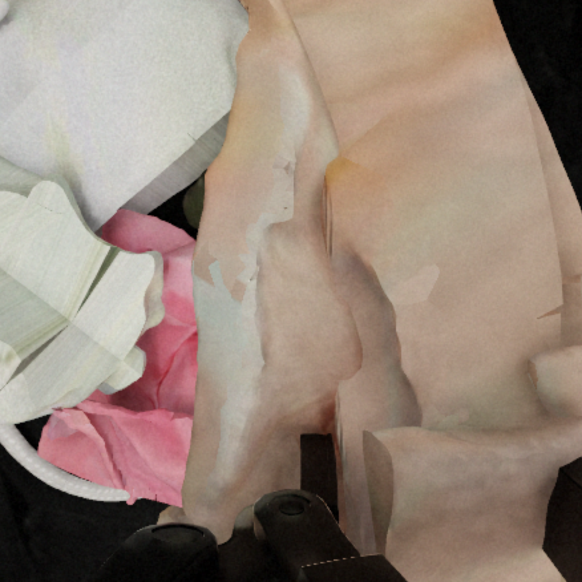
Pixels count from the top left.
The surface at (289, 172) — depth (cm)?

Roughly 13.7cm.

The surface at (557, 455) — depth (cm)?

Roughly 13.8cm.

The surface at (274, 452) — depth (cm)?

Roughly 15.8cm.

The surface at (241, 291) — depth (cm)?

Roughly 14.1cm.

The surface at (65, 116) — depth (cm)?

Roughly 34.6cm.

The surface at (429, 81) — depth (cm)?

Roughly 15.6cm.

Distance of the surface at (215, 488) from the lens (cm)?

Roughly 14.6cm from the viewpoint.

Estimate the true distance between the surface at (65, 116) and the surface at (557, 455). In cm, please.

Roughly 28.4cm in a straight line.

